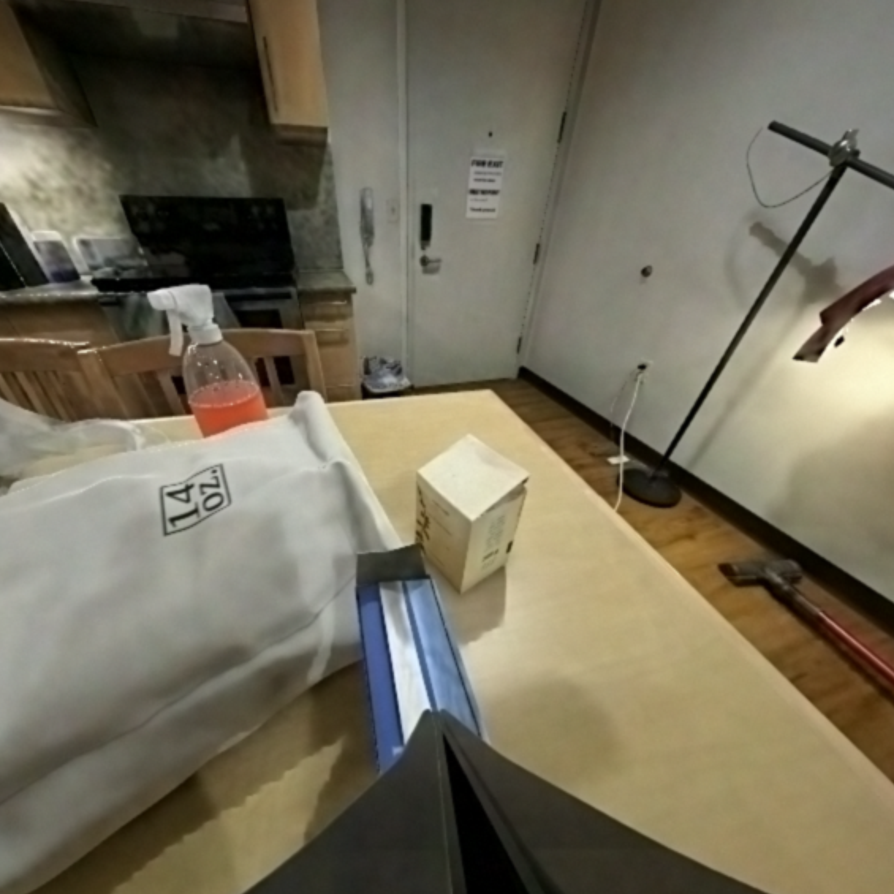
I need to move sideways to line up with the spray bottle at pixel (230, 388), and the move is 22.3 centimeters left.
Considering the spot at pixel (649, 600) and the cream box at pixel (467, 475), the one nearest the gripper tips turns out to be the cream box at pixel (467, 475).
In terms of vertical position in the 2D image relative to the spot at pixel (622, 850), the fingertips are further up.
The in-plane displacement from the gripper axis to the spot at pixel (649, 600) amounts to 23.5 centimeters right and 12.8 centimeters down.
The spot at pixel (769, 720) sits 34.3 centimeters from the gripper's fingertips.
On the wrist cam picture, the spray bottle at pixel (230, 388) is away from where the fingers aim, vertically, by 8.1 centimeters up.
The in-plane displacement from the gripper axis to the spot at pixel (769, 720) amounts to 26.8 centimeters right and 16.7 centimeters down.
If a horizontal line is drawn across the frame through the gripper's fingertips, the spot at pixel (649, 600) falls above it.
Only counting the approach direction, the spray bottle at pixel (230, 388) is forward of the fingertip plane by 32.9 centimeters.
